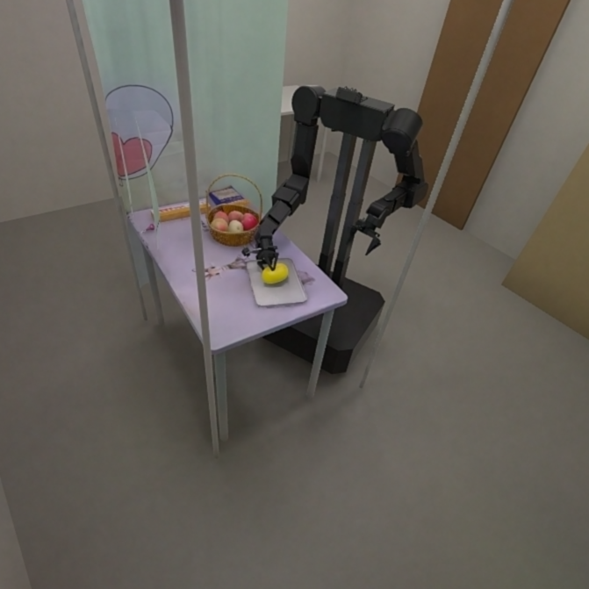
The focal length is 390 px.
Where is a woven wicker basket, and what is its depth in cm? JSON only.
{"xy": [234, 237], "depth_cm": 174.2}
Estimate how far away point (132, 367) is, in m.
2.15
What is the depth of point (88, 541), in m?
1.55
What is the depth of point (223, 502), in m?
1.71
